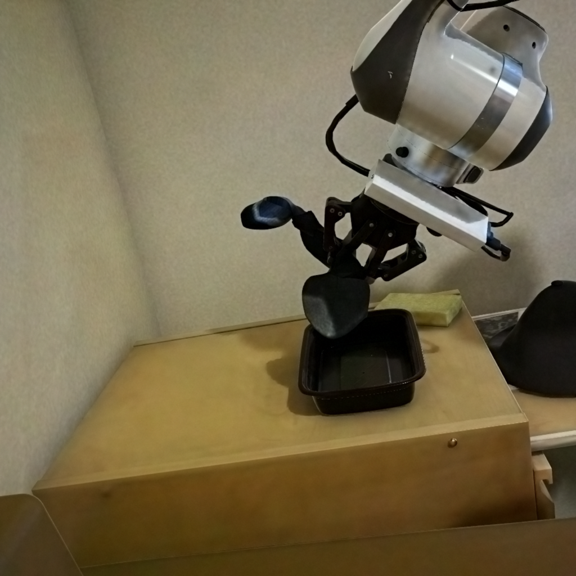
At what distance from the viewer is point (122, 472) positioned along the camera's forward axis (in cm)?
76.6

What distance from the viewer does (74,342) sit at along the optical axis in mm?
923

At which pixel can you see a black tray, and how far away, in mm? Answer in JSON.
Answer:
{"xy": [343, 365], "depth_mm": 905}

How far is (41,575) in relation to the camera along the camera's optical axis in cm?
50.8

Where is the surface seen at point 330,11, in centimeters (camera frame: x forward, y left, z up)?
(103.4, -6.5, 42.1)

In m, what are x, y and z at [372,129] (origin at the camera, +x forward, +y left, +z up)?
(1.090, -0.135, 0.254)

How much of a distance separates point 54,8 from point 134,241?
39.0 centimetres

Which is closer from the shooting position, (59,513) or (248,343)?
(59,513)

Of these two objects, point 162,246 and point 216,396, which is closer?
point 216,396

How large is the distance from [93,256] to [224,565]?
0.53m

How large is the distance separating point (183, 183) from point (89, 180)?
0.542 feet

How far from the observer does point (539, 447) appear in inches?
29.34

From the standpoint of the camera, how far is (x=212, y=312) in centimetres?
123.3

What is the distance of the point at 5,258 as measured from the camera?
2.588ft

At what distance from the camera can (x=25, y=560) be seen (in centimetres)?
49.7

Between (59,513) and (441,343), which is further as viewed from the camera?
(441,343)

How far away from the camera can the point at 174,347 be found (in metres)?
1.08

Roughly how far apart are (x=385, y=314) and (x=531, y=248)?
13.43 inches

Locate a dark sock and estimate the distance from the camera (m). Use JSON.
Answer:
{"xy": [346, 289], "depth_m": 0.768}
